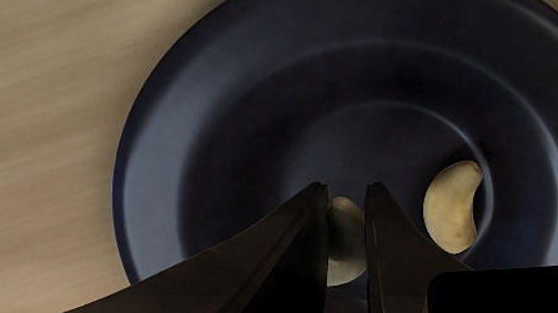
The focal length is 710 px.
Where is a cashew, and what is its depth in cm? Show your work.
Pixel: (450, 235)
Edge pixels: (423, 203), (472, 208)
Size in pixels = √((472 − 423)² + (208 − 203)²) = 49 px
True size ≈ 1.0 cm
Depth = focal length × true size / size in pixels = 710 × 1.0 / 49 = 14.5 cm
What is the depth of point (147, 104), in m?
0.137
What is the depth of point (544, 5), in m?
0.131
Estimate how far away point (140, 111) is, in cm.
13.8
